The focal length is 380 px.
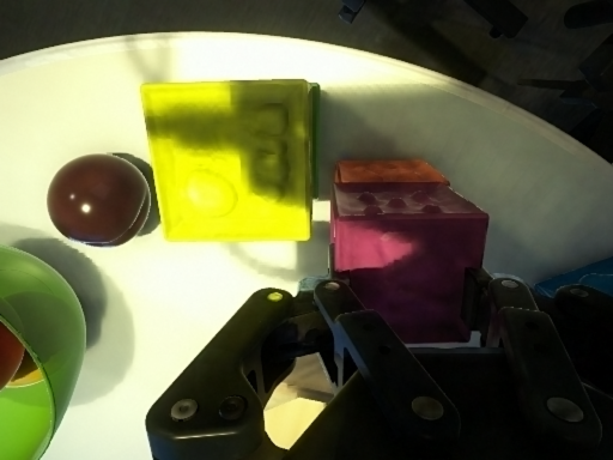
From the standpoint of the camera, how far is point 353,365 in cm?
10.3

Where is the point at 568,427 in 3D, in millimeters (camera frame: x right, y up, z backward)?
(46, -35, -67)

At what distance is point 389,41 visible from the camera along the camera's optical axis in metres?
1.164

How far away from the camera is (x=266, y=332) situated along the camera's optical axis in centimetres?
10.7

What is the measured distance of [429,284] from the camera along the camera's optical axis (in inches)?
5.73

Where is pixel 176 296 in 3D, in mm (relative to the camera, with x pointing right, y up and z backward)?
(-92, -47, -271)

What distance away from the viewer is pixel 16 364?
19.9 centimetres

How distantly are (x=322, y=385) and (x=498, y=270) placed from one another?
5.47 inches

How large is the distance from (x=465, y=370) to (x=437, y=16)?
4.240 feet

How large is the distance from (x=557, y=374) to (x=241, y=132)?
10.7 centimetres

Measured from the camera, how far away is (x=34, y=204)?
24.9cm

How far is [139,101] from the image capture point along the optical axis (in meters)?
0.224

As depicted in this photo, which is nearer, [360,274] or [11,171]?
[360,274]

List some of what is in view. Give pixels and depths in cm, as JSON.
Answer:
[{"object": "green block", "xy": [315, 137], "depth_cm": 17.7}, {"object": "yellow-green block", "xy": [205, 132], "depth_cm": 12.8}, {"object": "red block", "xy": [422, 171], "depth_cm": 21.1}, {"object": "dark red plum", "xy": [90, 215], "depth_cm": 19.6}]

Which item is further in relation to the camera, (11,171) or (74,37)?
(74,37)

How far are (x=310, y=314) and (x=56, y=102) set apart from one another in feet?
0.687

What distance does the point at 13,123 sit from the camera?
231mm

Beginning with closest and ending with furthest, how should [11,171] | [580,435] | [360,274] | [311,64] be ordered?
[580,435] < [360,274] < [311,64] < [11,171]
